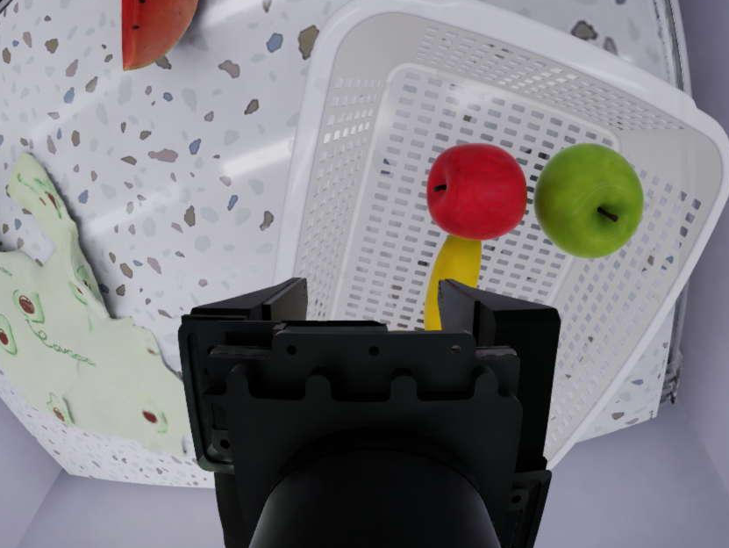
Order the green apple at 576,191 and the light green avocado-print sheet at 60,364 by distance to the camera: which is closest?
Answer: Measured from the camera, the closer of the green apple at 576,191 and the light green avocado-print sheet at 60,364 is the green apple.
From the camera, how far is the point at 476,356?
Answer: By my estimate, the point at 476,356 is 98 millimetres from the camera.
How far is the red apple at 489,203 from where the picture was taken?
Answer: The distance between the camera and the red apple at 489,203 comes out to 241 millimetres.
